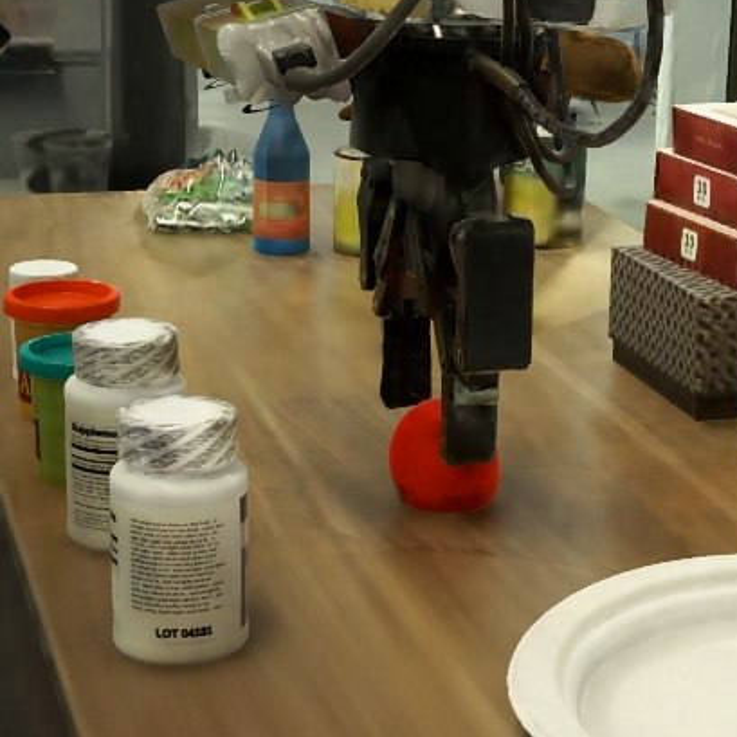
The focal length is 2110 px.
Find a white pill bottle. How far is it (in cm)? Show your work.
Pixel: (163, 528)
Opposite edges: (178, 475), (181, 664)
Span in the image = sqrt((181 - 178)**2 + (664 - 475)**2) = 189 px
Physical span ~ 6.5 cm
Distance from the camera = focal length * physical span / span in the image = 2110 * 6.5 / 189 = 72.6 cm
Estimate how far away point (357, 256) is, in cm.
128.9
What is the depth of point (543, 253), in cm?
132.1
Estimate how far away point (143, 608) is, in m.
0.700
